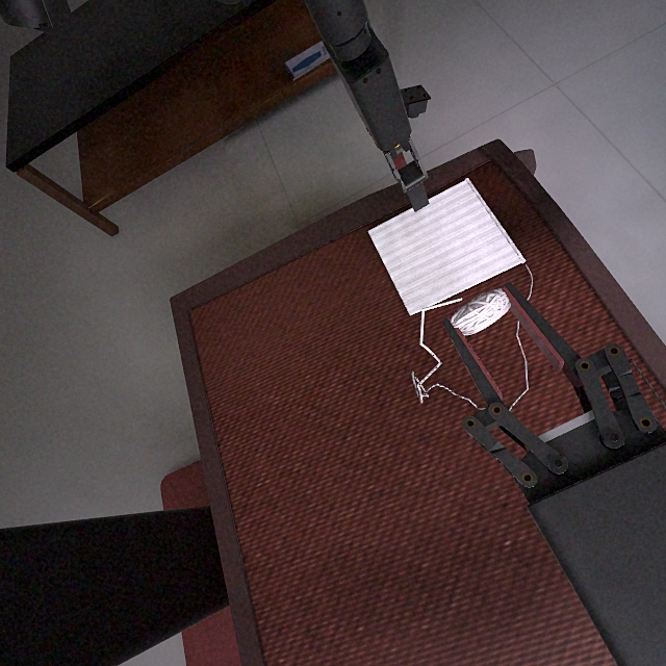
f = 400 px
The small white yarn ball — real length?
A: 0.04 m
B: 0.02 m
-> A: 0.04 m
Can you see whether the small white yarn ball or the white knitted fabric is farther from the camera?
A: the white knitted fabric
B: the small white yarn ball
-> A: the white knitted fabric
